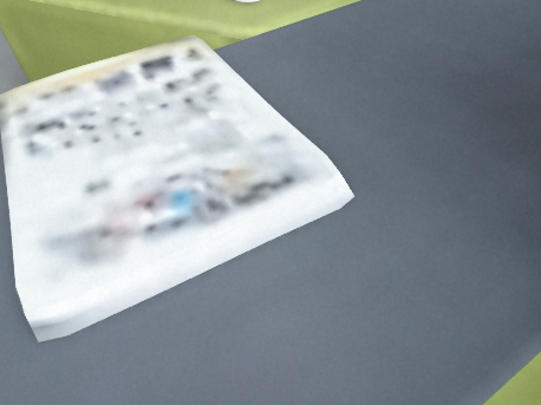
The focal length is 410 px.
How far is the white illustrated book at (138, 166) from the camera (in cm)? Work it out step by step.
Actual size: about 24.6 cm
Opposite edges: (10, 226), (270, 105)
Size in the image = sqrt((270 - 10)^2 + (226 - 105)^2) = 287 px
Distance = focal length * actual size / size in the image = 410 * 24.6 / 287 = 35.1 cm
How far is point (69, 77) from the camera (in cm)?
47.2
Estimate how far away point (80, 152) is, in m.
0.369
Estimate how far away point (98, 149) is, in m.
0.371
